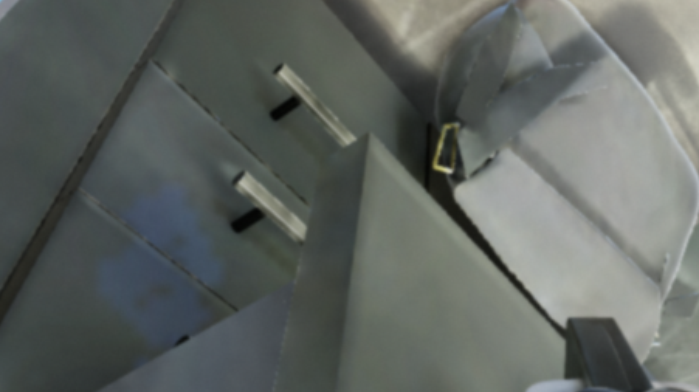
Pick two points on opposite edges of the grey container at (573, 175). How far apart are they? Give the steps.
True size ≈ 44.4 cm
Endpoints: (464, 32), (682, 317)
Apparent size = √((682 − 464)² + (317 − 32)²) = 359 px
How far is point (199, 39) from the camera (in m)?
0.589
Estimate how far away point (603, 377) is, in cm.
14.1
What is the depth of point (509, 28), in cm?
76.9
